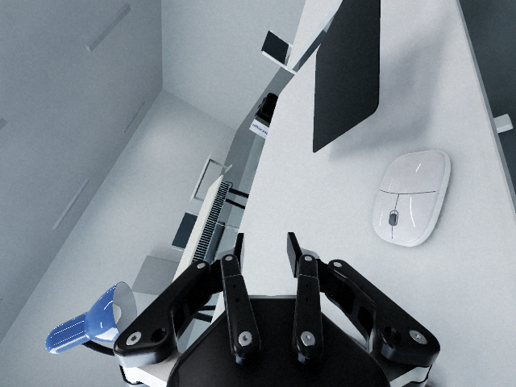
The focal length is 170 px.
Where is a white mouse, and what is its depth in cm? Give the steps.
Position in the image: (395, 216)
Edges: (397, 244), (423, 151)
Span in the image = sqrt((423 - 397)^2 + (244 - 151)^2) = 97 px
Actual span: about 11.0 cm
Distance = focal length * actual span / span in the image = 170 * 11.0 / 97 = 19.3 cm
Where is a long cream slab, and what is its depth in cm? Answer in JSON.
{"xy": [210, 215], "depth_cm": 141.3}
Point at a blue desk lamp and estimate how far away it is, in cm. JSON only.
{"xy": [84, 326], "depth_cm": 33.4}
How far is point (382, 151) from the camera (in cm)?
26.0
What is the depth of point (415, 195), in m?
0.18
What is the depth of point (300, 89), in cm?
66.5
